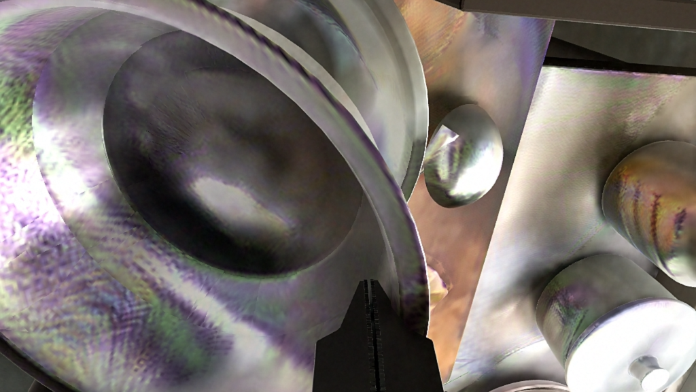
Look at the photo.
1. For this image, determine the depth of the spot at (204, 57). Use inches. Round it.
7
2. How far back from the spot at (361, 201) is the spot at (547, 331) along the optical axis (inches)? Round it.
13
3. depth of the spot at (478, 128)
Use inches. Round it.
15
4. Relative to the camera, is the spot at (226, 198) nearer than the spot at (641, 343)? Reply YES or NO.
YES
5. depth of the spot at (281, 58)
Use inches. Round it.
4
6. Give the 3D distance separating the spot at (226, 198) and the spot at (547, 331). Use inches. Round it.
17
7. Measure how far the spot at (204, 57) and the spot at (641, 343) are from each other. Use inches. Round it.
19
